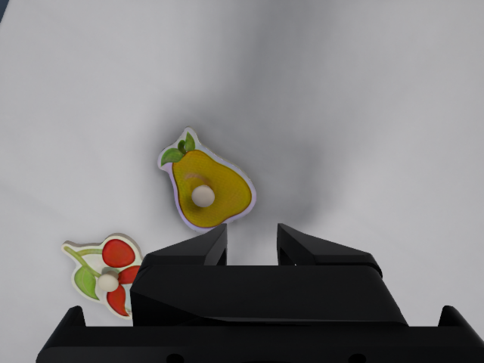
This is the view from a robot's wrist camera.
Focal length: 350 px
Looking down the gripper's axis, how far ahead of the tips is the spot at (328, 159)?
about 3.2 cm
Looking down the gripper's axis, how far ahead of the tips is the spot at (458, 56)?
about 3.3 cm
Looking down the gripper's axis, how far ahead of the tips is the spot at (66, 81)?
about 3.3 cm
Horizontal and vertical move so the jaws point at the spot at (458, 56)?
right by 10.7 cm, up by 8.7 cm
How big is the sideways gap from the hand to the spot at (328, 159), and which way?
right by 4.5 cm
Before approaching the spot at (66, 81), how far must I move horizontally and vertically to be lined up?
left by 9.9 cm, up by 7.4 cm
